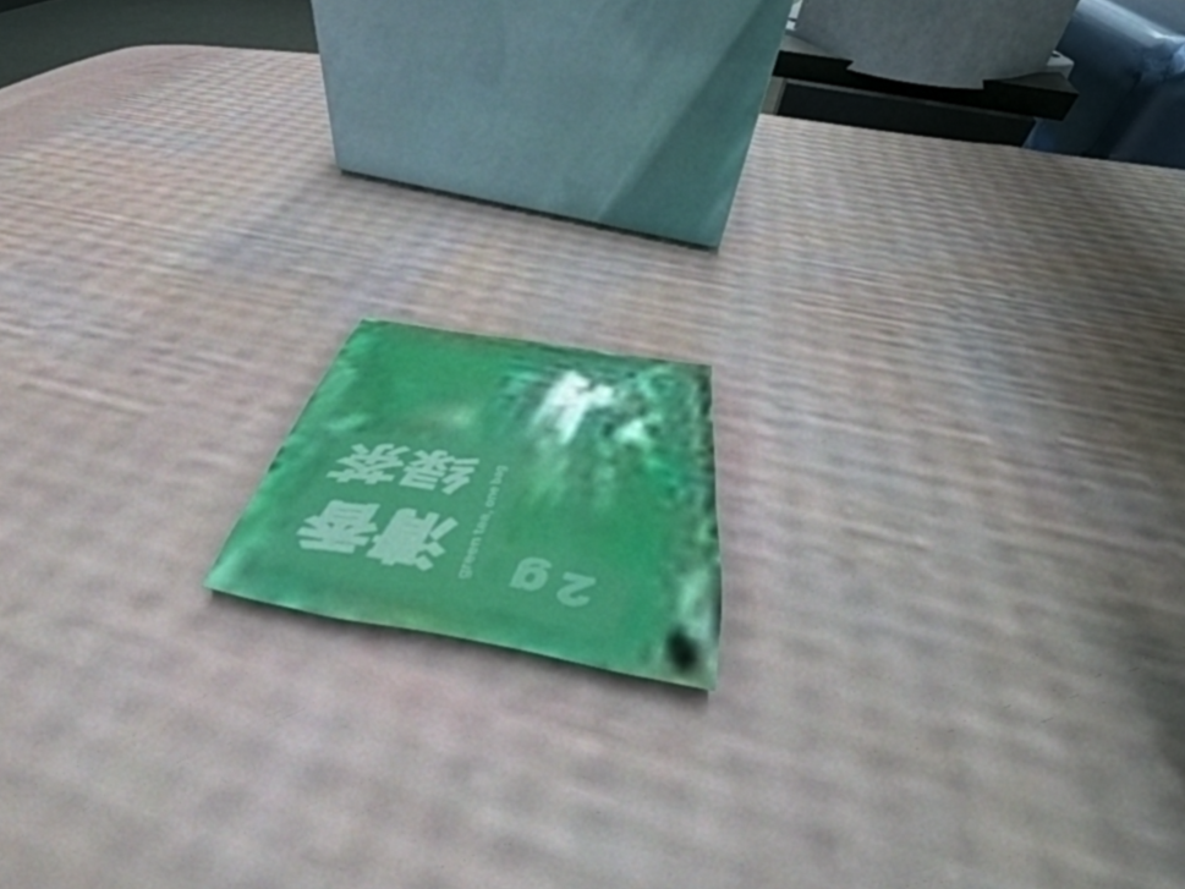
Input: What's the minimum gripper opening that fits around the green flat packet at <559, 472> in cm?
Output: 10.0 cm.
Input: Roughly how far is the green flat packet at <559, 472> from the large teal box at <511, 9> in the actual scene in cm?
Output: 15.4 cm.
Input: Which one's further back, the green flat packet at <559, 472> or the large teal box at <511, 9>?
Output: The large teal box.
